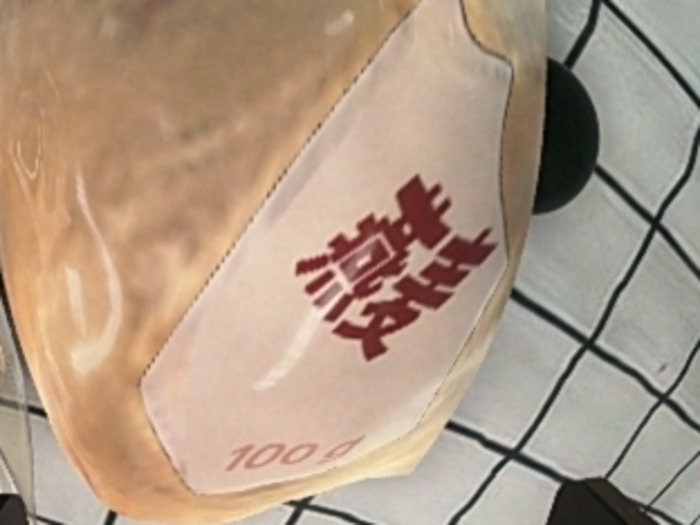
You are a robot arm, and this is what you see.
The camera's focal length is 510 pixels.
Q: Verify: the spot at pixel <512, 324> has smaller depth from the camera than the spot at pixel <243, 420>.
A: no
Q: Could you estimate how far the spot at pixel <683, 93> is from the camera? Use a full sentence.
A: The camera is separated from the spot at pixel <683, 93> by 11.7 centimetres.
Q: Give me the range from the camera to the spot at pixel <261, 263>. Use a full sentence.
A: The camera sees the spot at pixel <261, 263> at a depth of 6.1 centimetres.
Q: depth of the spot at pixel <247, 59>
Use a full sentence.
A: The camera is separated from the spot at pixel <247, 59> by 5.8 centimetres.
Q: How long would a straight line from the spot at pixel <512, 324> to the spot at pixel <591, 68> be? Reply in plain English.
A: Straight-line distance, the spot at pixel <512, 324> to the spot at pixel <591, 68>: 6.5 centimetres.
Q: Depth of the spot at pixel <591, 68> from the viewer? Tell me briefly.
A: The depth at the spot at pixel <591, 68> is 10.9 centimetres.
